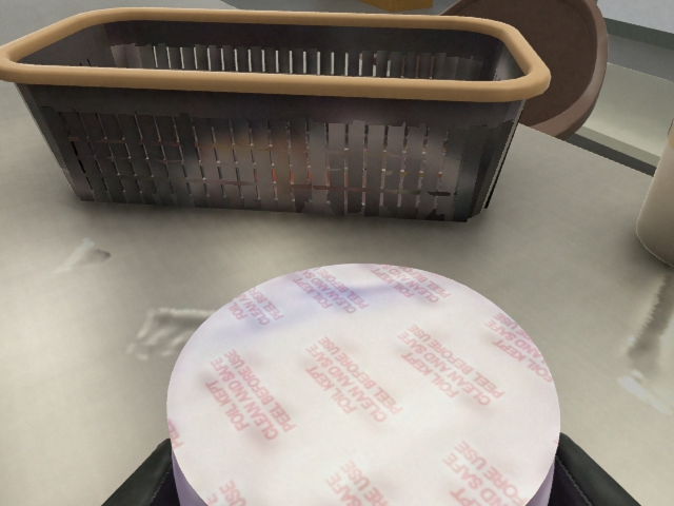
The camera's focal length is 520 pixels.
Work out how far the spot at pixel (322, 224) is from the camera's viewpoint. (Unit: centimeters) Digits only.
27.5
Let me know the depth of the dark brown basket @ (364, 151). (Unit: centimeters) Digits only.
25.3
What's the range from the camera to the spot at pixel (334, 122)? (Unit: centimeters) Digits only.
24.4
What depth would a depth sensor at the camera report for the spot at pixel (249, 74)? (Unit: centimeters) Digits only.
23.1
